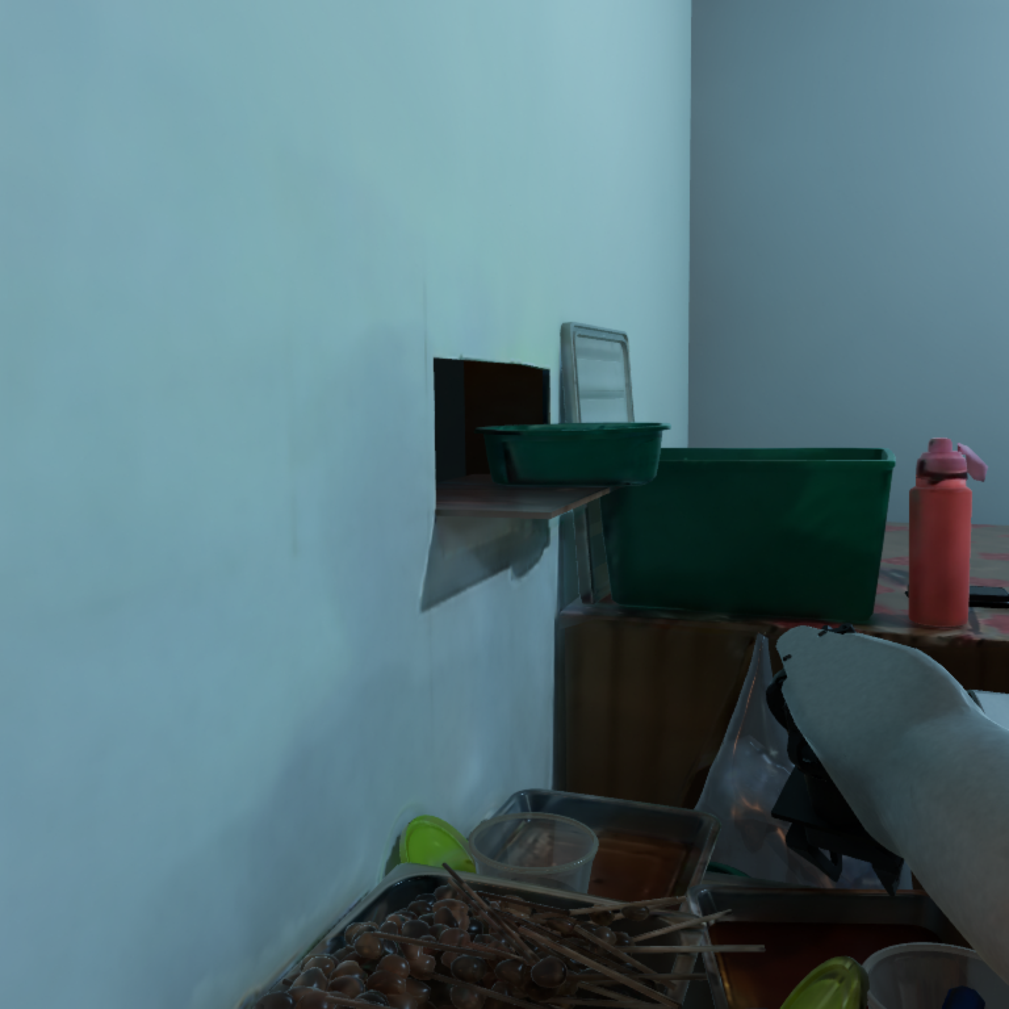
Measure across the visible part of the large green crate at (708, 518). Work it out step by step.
Physical span ≈ 43.4 cm
Edges: (603, 534), (884, 534)
Apparent span = 884 - 603 = 281 px
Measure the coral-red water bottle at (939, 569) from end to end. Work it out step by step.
Physical span ≈ 21.9 cm
Edges: (939, 626), (940, 480)
Apparent span = √((940 - 939)² + (626 - 480)²) = 146 px
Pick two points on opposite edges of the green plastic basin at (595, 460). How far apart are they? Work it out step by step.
Physical span ≈ 24.6 cm
Edges: (486, 453), (660, 453)
Apparent span = 660 - 486 = 174 px
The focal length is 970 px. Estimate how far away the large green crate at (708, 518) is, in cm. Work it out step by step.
Depth = focal length · physical span / apparent span = 970 · 43.4 / 281 = 149.8 cm
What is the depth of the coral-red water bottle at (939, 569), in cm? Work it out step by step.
Depth = focal length · physical span / apparent span = 970 · 21.9 / 146 = 145.5 cm
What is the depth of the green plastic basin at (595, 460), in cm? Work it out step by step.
Depth = focal length · physical span / apparent span = 970 · 24.6 / 174 = 137.1 cm
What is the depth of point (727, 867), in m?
1.400
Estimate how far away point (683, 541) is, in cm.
157.3
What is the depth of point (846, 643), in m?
0.654
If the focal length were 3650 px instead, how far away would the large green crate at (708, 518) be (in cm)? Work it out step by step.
Depth = focal length · physical span / apparent span = 3650 · 43.4 / 281 = 563.7 cm
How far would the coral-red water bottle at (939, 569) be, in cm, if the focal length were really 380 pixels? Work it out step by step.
Depth = focal length · physical span / apparent span = 380 · 21.9 / 146 = 57.0 cm
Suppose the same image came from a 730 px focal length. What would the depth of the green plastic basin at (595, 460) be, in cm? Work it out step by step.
Depth = focal length · physical span / apparent span = 730 · 24.6 / 174 = 103.2 cm
